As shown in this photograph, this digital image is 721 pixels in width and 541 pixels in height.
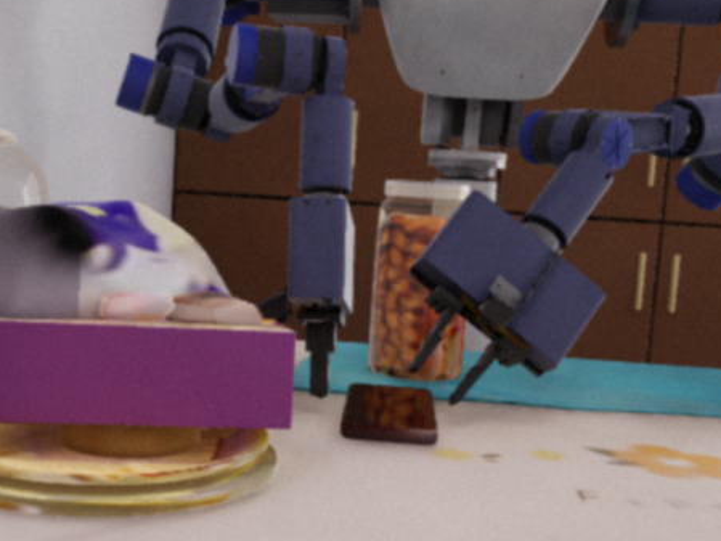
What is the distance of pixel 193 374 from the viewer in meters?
0.659

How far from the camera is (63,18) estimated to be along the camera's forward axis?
160.3cm

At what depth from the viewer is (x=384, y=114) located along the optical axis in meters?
2.502

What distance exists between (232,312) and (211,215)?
185.2 centimetres

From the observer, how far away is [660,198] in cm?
250.8

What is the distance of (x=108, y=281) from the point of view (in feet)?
2.253

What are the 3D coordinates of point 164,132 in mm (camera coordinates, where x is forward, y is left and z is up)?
(2412, 467, 329)

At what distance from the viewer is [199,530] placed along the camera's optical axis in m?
0.571

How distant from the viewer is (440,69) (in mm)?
1508

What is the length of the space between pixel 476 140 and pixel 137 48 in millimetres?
839

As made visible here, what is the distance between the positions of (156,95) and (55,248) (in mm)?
563

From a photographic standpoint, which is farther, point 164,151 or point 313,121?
point 164,151

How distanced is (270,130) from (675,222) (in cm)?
101.5

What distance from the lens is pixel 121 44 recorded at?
1.965 m

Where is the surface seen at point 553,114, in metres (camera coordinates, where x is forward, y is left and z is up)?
(0.998, -0.186, 0.150)

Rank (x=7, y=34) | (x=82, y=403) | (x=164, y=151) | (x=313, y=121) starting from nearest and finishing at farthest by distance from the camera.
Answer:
1. (x=82, y=403)
2. (x=313, y=121)
3. (x=7, y=34)
4. (x=164, y=151)

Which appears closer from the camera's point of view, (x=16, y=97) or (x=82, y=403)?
(x=82, y=403)
